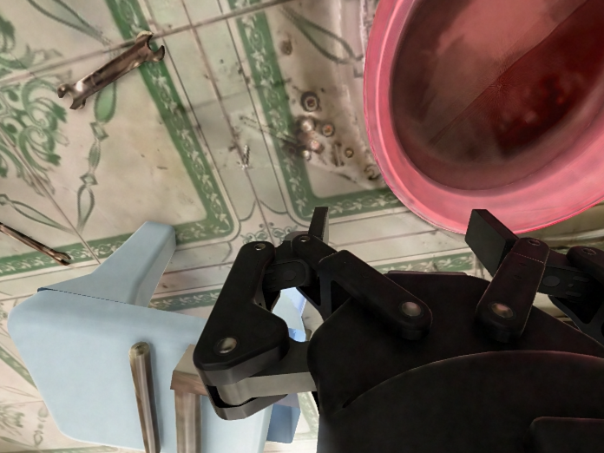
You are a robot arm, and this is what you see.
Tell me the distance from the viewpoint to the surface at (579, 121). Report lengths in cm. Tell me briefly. Maybe 23.0 centimeters.
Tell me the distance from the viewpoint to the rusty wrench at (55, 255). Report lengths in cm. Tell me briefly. Maybe 47.7 centimeters.
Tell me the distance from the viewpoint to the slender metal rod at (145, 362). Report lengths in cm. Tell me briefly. Maybe 25.3 centimeters.
